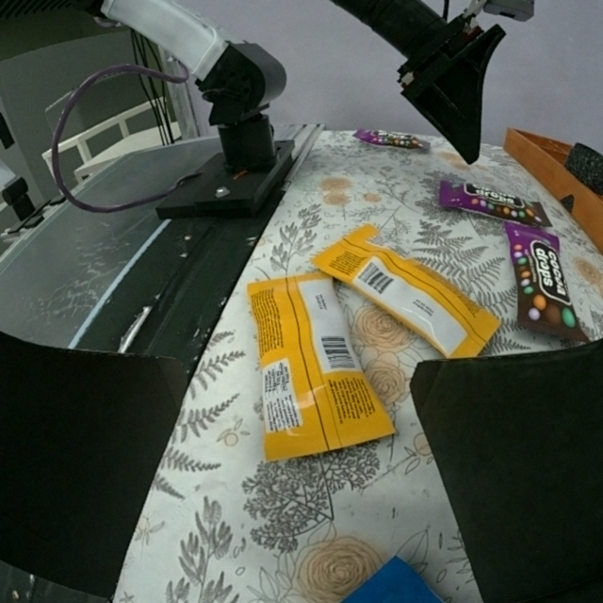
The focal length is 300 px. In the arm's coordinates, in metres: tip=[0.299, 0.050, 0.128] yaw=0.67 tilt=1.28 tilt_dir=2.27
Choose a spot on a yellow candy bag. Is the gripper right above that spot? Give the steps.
Yellow candy bag: pixel (333, 412)
Going straight down, the gripper lands at: (312, 424)
Gap right in the picture ≈ 0.009 m
Gap up in the picture ≈ 0.005 m
Picture right, in the arm's axes = (cos(yaw), sin(yaw)) = (cos(0.67), sin(0.67)) = (0.784, 0.621)
Picture up, in the arm's axes = (-sin(yaw), cos(yaw)) = (-0.621, 0.784)
Move = gap right × picture right + gap up × picture up = 0.009 × (0.784, 0.621) + 0.005 × (-0.621, 0.784) = (0.004, 0.010) m
Goal = tip + move = (0.299, 0.050) + (0.004, 0.010) = (0.303, 0.060) m
Length of the move = √(0.004² + 0.010²) = 0.011 m
Lined up (within 0.02 m)? 0.011 < 0.02, so yes
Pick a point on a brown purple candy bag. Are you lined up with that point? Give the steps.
Brown purple candy bag: pixel (536, 252)
Going straight down, the gripper lands at: (312, 424)
Gap right in the picture ≈ 0.195 m
Gap up in the picture ≈ 0.114 m
Picture right, in the arm's axes = (cos(yaw), sin(yaw)) = (cos(0.67), sin(0.67)) = (0.784, 0.621)
Picture up, in the arm's axes = (-sin(yaw), cos(yaw)) = (-0.621, 0.784)
Move = gap right × picture right + gap up × picture up = 0.195 × (0.784, 0.621) + 0.114 × (-0.621, 0.784) = (0.082, 0.210) m
Goal = tip + move = (0.299, 0.050) + (0.082, 0.210) = (0.381, 0.260) m
Length of the move = √(0.082² + 0.210²) = 0.225 m
Lined up (within 0.02 m)? 0.225 ≥ 0.02, so no
